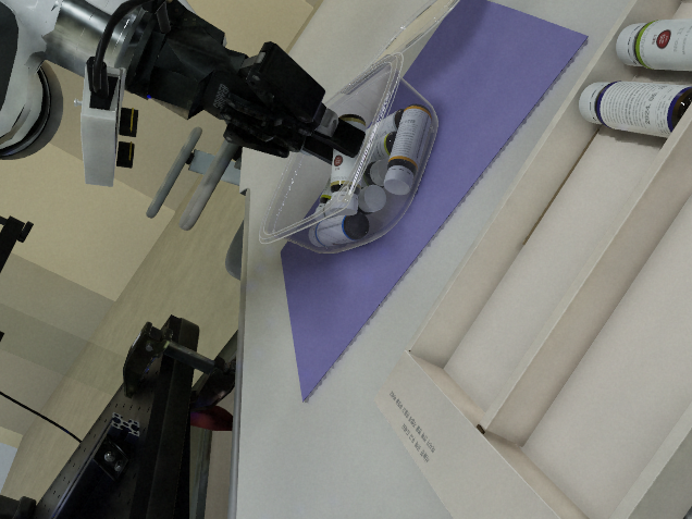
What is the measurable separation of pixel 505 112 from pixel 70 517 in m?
0.587

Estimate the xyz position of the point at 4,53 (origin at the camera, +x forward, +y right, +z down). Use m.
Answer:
(0.471, -0.227, -0.137)

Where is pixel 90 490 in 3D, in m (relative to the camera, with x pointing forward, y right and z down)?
(0.724, -0.261, 0.236)

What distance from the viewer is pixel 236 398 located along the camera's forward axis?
68.6cm

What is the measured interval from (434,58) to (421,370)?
37.3 centimetres

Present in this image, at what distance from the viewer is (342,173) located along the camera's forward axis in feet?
1.786

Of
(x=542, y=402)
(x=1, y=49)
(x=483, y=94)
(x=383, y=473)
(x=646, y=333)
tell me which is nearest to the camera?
(x=646, y=333)

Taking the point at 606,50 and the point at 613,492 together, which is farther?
the point at 606,50

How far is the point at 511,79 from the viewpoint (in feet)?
1.661

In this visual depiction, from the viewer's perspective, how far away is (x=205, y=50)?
1.645 feet

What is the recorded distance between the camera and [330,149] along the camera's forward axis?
0.569m

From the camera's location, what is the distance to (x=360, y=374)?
49.4cm

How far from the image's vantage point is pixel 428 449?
0.342 m

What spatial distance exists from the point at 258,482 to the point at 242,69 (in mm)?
313

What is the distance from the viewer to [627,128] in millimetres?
350

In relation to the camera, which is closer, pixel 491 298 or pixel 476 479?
pixel 476 479

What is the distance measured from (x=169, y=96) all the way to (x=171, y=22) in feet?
0.169
